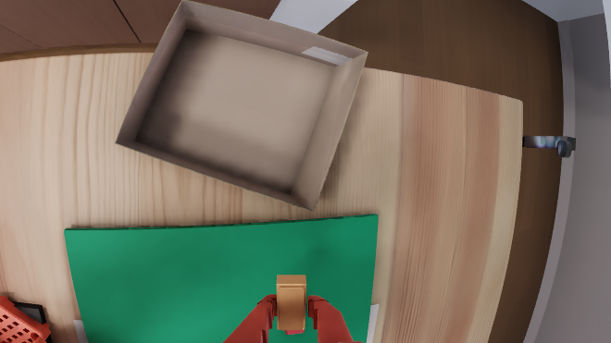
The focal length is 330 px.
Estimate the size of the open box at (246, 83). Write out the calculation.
Physical size: about 10.7 cm
Endpoints: (214, 179), (268, 19)
Size in the image = sqrt((268 - 214)^2 + (179 - 19)^2) = 169 px
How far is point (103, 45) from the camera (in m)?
0.830
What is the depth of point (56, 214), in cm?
20.9
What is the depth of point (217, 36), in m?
0.225
